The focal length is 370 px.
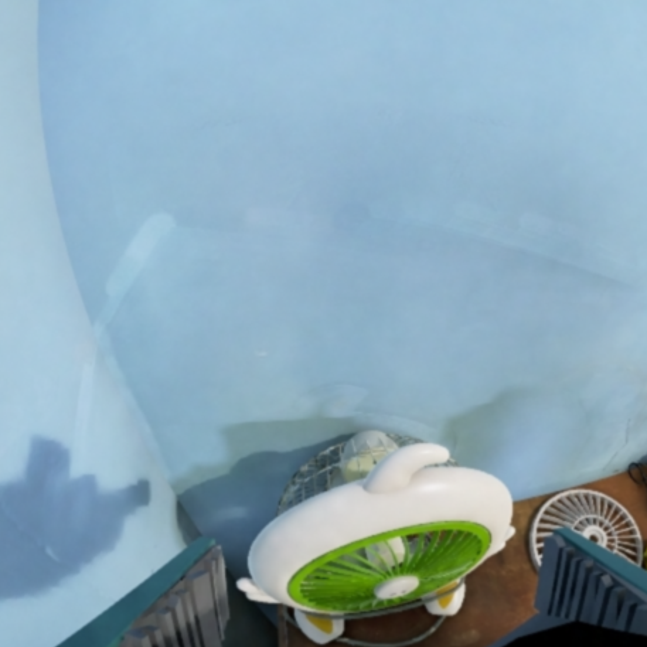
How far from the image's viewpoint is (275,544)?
23.4cm

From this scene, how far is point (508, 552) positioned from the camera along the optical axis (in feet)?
1.235

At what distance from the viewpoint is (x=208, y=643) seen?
5.6 cm

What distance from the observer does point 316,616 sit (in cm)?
30.2

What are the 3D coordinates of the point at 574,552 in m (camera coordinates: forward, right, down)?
(0.058, 0.055, 0.052)

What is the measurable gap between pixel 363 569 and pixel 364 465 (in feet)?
0.306

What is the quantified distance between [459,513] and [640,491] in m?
0.466

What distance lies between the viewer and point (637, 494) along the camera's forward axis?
1.299ft

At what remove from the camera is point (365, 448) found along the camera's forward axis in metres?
0.301

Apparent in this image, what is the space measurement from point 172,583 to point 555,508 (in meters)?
0.559

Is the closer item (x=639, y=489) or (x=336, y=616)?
(x=336, y=616)

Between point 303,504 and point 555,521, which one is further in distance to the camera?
point 555,521

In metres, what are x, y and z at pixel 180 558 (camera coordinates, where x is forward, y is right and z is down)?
(0.066, -0.032, 0.051)

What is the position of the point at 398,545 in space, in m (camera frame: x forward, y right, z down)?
(0.285, 0.063, 0.198)

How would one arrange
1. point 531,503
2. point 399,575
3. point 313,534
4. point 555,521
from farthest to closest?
point 531,503, point 555,521, point 399,575, point 313,534

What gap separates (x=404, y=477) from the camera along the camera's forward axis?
0.218m

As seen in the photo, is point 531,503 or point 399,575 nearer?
point 399,575

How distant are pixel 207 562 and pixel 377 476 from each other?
0.169 m

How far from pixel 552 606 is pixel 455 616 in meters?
0.386

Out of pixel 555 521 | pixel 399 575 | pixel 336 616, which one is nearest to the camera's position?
pixel 399 575

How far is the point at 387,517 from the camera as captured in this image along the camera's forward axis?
22.0cm

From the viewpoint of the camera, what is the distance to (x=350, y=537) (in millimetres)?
222

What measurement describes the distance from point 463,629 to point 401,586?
0.554ft
